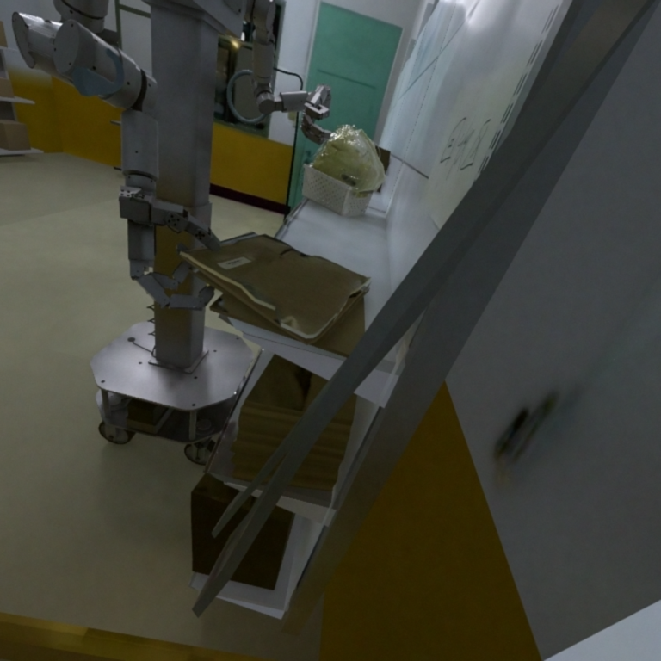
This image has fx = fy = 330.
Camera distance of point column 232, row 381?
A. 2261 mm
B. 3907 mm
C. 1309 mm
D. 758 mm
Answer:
C
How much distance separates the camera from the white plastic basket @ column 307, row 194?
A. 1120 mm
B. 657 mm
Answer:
A
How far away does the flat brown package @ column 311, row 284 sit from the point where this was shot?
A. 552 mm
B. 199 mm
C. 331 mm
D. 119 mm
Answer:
A
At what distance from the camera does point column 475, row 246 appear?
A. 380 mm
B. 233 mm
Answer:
A
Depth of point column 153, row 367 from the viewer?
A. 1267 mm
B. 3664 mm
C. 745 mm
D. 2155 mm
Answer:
A
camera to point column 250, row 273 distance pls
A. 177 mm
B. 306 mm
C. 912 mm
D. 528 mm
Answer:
D
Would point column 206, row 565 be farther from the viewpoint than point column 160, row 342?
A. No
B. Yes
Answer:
A
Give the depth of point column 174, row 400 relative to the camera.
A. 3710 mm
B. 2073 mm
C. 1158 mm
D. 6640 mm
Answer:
C
